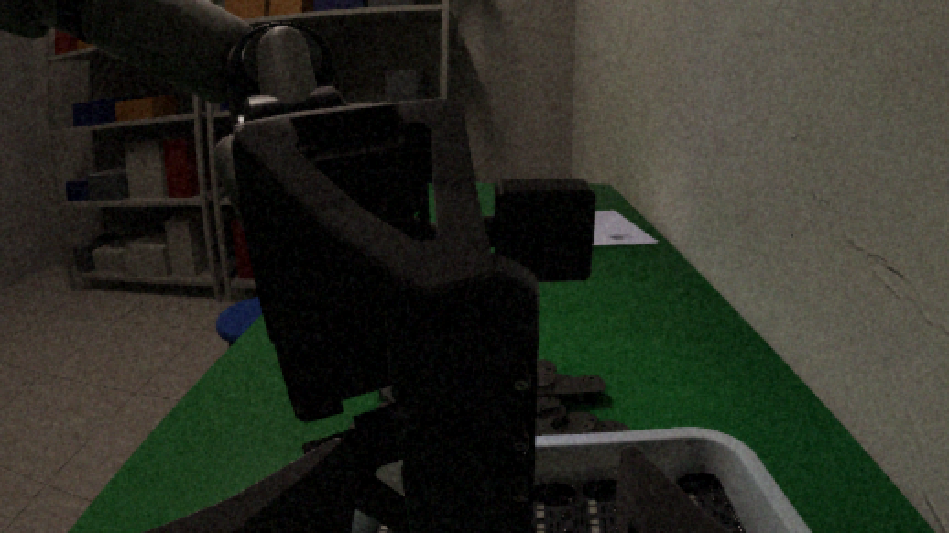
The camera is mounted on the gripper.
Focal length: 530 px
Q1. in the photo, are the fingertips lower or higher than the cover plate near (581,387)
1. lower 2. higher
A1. 1.

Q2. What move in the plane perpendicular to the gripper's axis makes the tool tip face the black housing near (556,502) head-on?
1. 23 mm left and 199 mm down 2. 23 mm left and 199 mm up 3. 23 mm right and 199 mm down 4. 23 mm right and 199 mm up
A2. 3.

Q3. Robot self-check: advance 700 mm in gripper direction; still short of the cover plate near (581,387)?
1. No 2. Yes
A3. 1.

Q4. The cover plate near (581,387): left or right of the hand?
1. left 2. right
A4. 2.

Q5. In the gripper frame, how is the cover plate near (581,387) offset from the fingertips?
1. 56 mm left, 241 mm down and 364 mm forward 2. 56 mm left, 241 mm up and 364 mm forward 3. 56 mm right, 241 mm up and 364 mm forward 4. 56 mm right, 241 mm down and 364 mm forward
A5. 4.

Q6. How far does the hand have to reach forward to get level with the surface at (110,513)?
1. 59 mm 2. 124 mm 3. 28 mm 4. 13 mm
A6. 2.

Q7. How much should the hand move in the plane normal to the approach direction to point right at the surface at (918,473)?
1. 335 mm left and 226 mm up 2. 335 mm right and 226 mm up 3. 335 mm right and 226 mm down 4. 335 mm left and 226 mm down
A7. 3.

